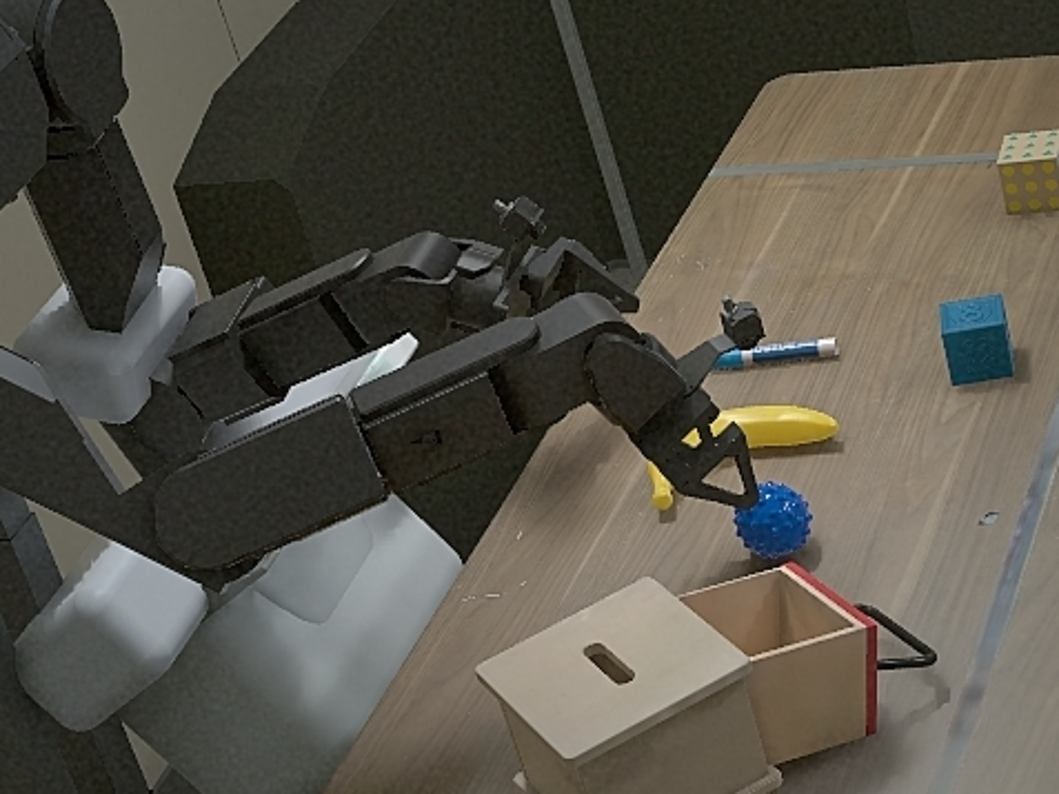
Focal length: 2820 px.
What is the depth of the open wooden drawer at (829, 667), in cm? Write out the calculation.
Actual size ≈ 14.3 cm
Edges: (776, 568), (866, 736)
Size in pixels = sqrt((866 - 776)^2 + (736 - 568)^2) = 191 px
Depth = focal length * actual size / size in pixels = 2820 * 14.3 / 191 = 211.1 cm
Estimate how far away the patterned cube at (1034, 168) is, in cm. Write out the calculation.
Actual size ≈ 7.7 cm
Edges: (1030, 133), (1039, 212)
Size in pixels = sqrt((1039 - 1030)^2 + (212 - 133)^2) = 80 px
Depth = focal length * actual size / size in pixels = 2820 * 7.7 / 80 = 271.4 cm
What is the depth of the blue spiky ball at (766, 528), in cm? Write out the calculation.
Actual size ≈ 5.7 cm
Edges: (750, 547), (798, 494)
Size in pixels = sqrt((798 - 750)^2 + (547 - 494)^2) = 72 px
Depth = focal length * actual size / size in pixels = 2820 * 5.7 / 72 = 223.2 cm
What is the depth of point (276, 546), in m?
2.052
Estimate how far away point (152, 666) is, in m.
2.437
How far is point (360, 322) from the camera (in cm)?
244.9
